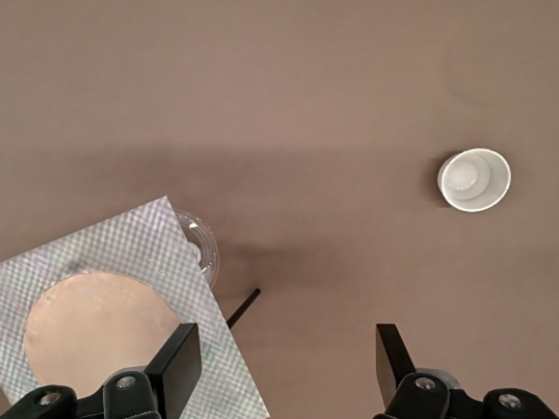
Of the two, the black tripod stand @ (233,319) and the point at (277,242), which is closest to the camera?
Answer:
The black tripod stand @ (233,319).
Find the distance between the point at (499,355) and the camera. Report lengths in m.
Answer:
0.318 metres.
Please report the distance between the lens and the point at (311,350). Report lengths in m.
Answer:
0.328 metres.
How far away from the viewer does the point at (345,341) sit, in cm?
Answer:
32.5 centimetres.
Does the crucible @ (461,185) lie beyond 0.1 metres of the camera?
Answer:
Yes.
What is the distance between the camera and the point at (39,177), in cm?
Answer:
31.4 centimetres.
